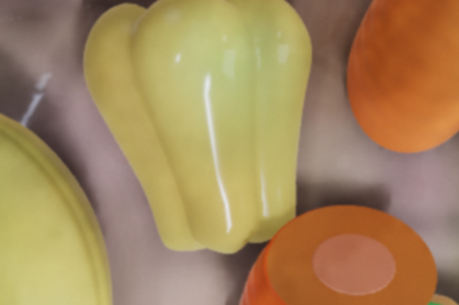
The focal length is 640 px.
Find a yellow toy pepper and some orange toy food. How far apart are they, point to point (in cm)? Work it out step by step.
Yellow toy pepper: at (200, 128), depth ≈ 12.9 cm
Orange toy food: at (354, 286), depth ≈ 13.3 cm
Offset across the image ≈ 4.5 cm
Depth offset = 13.3 - 12.9 = 0.4 cm
Total distance = √(offset across the image² + depth offset²) = √(4.5² + 0.4²) = 4.5 cm
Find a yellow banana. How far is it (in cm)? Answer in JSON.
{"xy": [39, 257], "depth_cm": 13.0}
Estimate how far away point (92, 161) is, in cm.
15.6
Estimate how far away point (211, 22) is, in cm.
12.3
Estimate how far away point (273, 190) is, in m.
0.143
